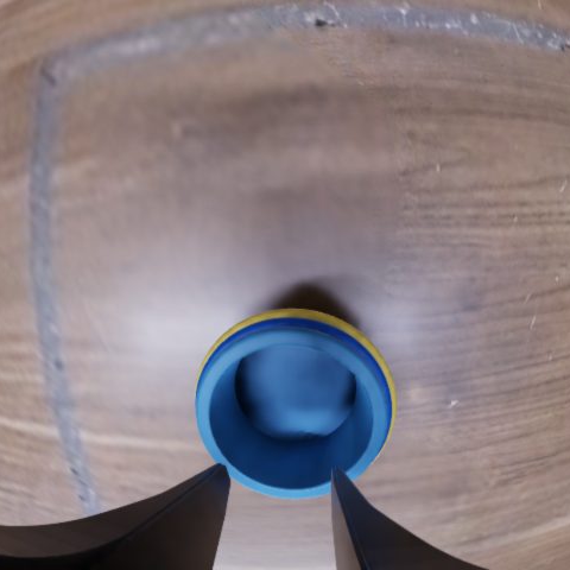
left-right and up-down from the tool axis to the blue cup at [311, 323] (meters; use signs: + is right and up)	0.01, 0.03
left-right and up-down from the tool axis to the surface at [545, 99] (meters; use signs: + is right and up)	0.15, 0.12
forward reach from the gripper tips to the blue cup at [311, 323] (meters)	0.05
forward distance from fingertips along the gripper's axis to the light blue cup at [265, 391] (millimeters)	64
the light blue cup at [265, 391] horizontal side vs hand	left
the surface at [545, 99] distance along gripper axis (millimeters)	147
